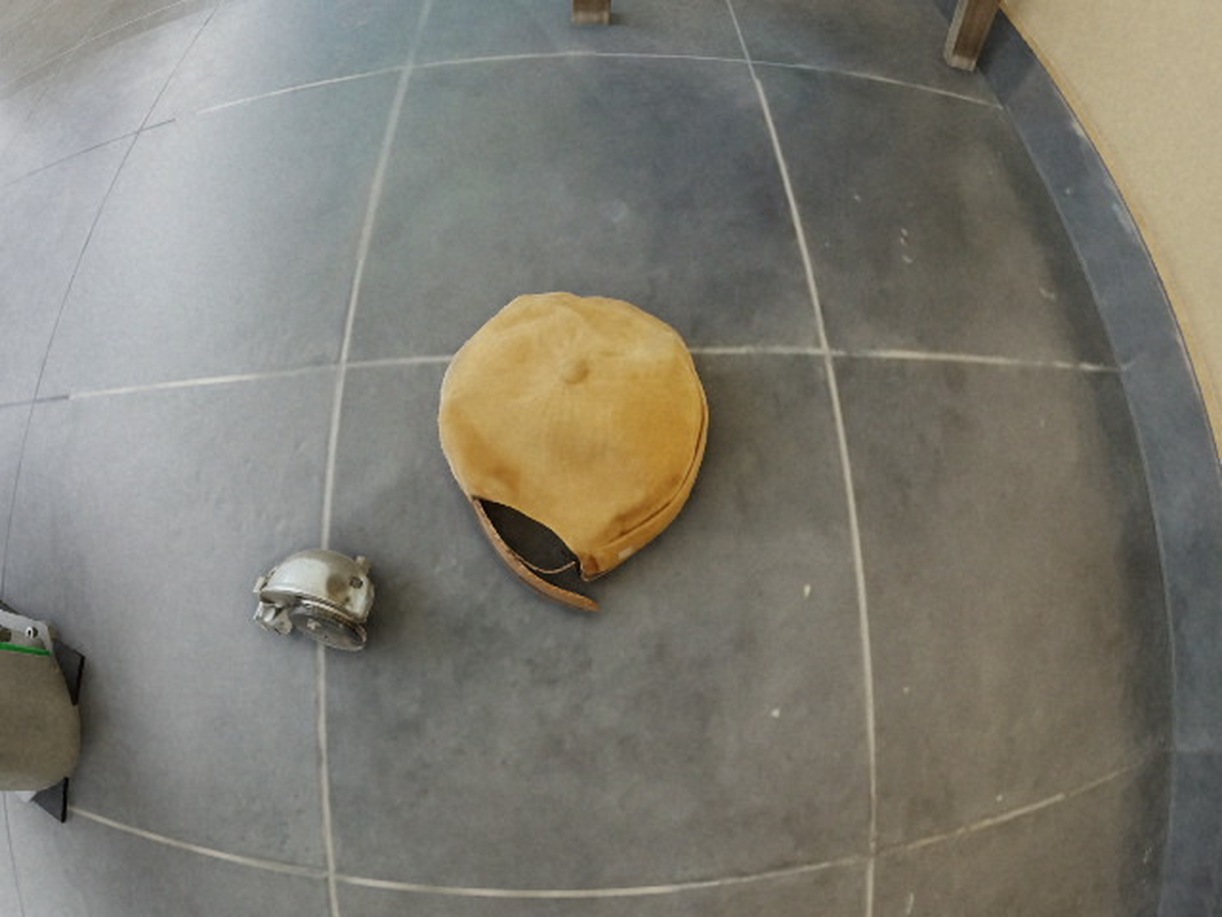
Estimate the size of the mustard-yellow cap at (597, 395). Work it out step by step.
True size: about 18.8 cm
Endpoints: (483, 532), (661, 320)
Size in pixels = sqrt((661 - 483)^2 + (532 - 320)^2) = 277 px
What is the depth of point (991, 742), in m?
0.388
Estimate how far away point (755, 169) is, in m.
0.547
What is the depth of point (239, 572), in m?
0.414
